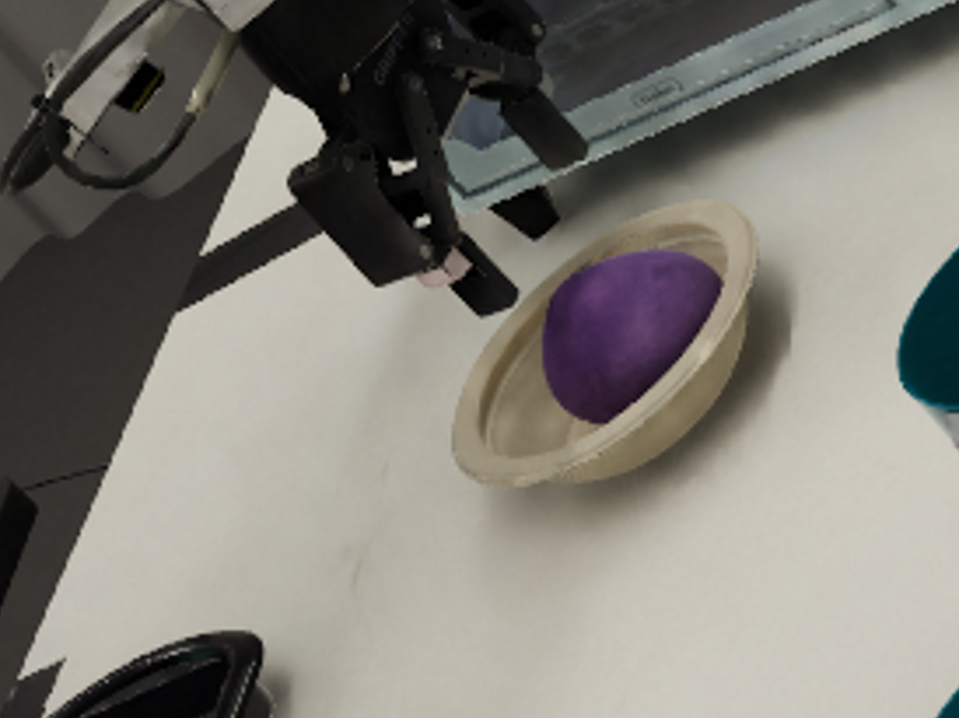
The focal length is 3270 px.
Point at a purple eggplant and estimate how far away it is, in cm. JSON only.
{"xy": [614, 306], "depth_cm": 131.5}
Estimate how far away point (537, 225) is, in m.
1.549
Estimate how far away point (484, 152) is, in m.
1.517
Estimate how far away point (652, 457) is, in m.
1.336
